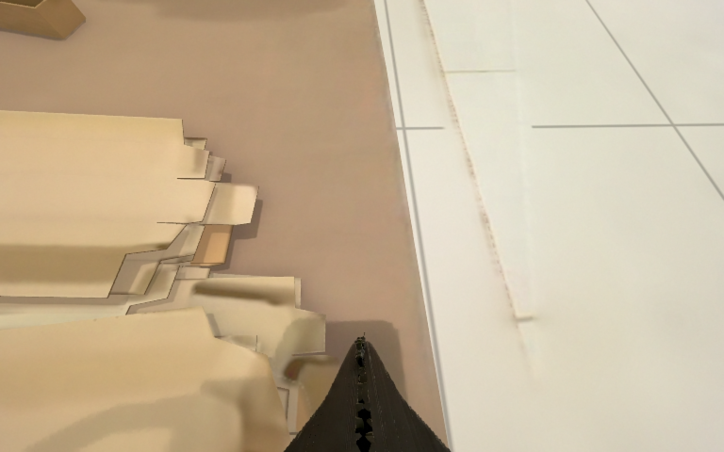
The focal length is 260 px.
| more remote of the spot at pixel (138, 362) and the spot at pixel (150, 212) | the spot at pixel (150, 212) |
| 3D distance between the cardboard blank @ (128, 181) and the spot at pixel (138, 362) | 7 cm |
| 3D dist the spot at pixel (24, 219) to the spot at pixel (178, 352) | 8 cm |
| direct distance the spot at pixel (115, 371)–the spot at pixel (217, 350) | 3 cm |
